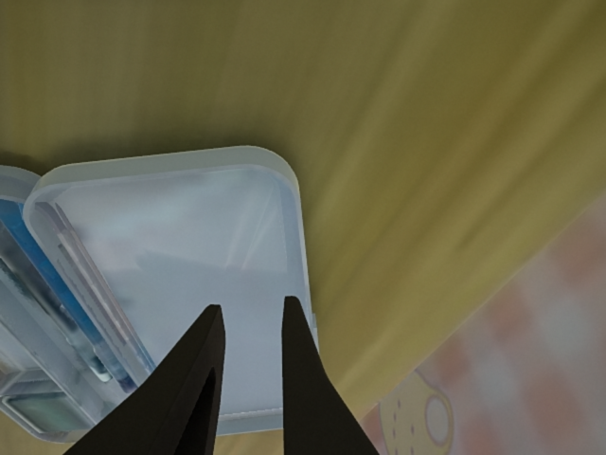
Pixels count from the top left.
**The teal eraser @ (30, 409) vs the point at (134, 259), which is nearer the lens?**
the point at (134, 259)

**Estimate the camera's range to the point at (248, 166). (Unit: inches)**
5.5 in

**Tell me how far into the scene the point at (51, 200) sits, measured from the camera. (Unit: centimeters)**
15.6 cm

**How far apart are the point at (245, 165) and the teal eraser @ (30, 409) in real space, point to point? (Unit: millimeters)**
214 mm

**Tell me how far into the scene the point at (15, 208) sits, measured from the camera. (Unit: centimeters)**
16.2 cm

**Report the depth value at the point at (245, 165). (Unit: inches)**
5.5 in

